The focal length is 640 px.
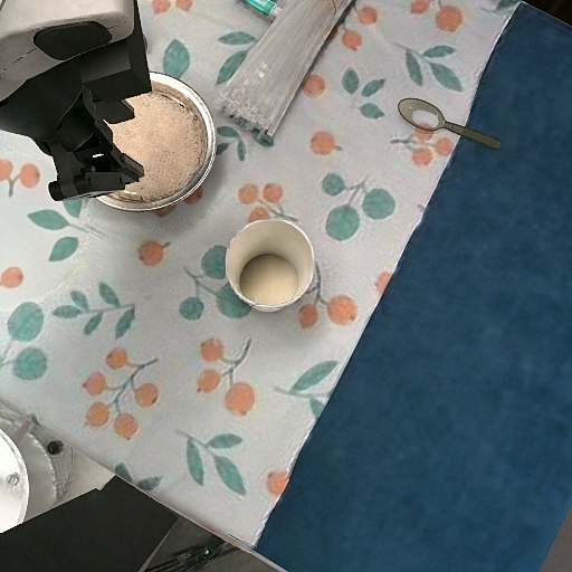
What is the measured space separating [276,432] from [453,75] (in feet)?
1.271

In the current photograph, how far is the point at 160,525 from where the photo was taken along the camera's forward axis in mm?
1090

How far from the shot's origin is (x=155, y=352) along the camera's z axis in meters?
0.570

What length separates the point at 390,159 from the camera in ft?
2.011

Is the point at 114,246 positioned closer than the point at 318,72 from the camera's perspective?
Yes

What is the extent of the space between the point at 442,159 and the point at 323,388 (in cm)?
24.8

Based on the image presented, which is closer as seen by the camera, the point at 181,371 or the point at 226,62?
the point at 181,371

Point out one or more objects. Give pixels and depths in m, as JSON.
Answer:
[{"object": "paper cup", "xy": [269, 248], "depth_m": 0.568}, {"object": "steel bowl", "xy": [159, 88], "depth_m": 0.588}, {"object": "spoon", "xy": [404, 107], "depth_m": 0.620}]

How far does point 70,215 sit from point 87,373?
5.84 inches

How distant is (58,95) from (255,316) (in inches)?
11.39

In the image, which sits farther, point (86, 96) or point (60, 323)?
point (60, 323)

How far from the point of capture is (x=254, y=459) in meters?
0.556

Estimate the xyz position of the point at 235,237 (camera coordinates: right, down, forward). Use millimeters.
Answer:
(-40, -39, 504)

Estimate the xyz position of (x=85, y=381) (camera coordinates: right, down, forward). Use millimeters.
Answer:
(-178, 85, 563)

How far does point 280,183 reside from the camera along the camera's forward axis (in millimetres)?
605

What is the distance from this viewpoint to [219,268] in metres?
0.587

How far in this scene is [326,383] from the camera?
571 millimetres

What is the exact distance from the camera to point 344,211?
602mm
